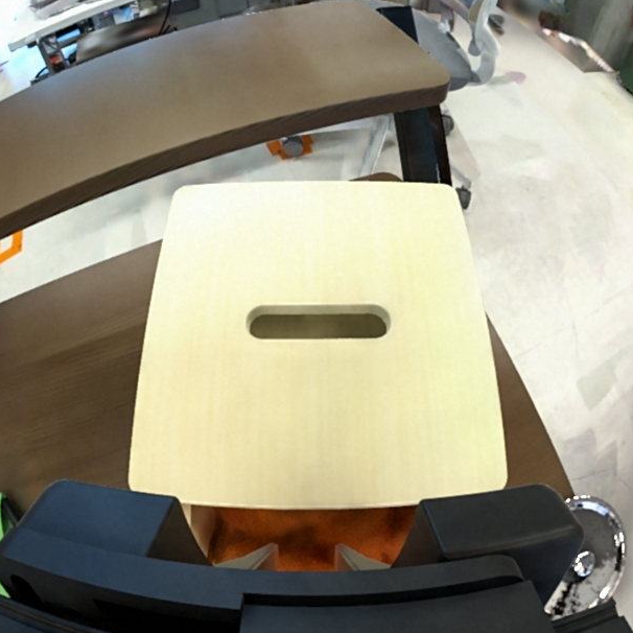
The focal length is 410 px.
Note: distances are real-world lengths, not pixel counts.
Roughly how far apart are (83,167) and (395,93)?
0.585ft

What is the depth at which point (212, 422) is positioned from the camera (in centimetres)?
15.0

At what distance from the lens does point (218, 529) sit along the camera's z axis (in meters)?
0.179

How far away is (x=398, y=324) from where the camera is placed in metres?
0.167

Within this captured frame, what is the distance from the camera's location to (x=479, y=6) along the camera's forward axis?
61.2 cm

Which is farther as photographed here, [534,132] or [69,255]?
[534,132]

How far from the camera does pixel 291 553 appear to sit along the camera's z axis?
0.160m

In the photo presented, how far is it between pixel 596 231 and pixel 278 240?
1.492 metres

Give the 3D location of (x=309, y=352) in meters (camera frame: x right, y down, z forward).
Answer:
(-0.003, 0.014, 0.162)

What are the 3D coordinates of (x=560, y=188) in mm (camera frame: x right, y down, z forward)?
(920, -464, 1300)

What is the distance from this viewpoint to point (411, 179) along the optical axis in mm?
337

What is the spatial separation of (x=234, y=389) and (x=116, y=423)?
15.1 centimetres

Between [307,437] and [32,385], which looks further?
[32,385]

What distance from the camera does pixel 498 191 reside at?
1.272m

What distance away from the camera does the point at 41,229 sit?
1169mm

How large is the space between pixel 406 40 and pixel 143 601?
0.313 metres

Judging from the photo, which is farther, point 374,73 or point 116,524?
point 374,73
